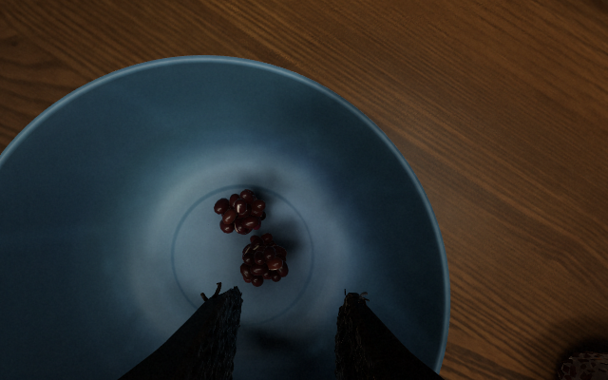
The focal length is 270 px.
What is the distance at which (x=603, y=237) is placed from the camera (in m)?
0.20

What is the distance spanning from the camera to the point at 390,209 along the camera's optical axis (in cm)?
11.5

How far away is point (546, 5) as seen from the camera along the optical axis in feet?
0.66

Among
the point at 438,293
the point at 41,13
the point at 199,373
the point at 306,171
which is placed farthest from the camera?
the point at 41,13

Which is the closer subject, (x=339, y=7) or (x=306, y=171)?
(x=306, y=171)

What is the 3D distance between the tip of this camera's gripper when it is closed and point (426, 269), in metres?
0.05

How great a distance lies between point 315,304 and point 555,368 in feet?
0.66

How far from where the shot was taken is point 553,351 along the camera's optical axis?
8.07 inches

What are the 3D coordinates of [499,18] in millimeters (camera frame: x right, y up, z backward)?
(142, 125, -199)

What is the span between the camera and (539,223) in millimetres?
203

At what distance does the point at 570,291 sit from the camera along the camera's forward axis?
0.20m

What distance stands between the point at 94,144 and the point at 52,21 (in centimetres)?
15.7

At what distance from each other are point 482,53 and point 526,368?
0.24 metres

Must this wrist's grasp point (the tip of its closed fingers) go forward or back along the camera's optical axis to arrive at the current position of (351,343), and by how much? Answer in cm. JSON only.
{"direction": "back", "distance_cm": 2.3}

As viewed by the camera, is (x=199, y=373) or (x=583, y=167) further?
(x=583, y=167)

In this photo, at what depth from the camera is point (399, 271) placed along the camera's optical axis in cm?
12.0

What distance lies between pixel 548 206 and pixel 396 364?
0.733 ft

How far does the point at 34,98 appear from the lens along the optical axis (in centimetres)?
19.2

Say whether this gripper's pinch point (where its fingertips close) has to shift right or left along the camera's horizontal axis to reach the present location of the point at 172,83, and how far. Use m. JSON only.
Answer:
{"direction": "left", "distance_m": 0.043}

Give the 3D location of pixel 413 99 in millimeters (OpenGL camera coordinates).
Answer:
(80, 66, -199)

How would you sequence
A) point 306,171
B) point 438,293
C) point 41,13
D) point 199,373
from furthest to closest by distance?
point 41,13
point 306,171
point 438,293
point 199,373

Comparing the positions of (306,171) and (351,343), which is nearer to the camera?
(351,343)

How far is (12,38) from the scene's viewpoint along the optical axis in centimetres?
19.0

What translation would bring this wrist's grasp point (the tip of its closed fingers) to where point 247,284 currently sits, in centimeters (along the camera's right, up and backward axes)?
(-2.7, -1.4, -6.2)

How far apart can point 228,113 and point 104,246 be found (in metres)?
0.10

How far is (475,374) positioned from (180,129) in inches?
10.28

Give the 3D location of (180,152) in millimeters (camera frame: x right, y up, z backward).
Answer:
(-66, 20, -145)
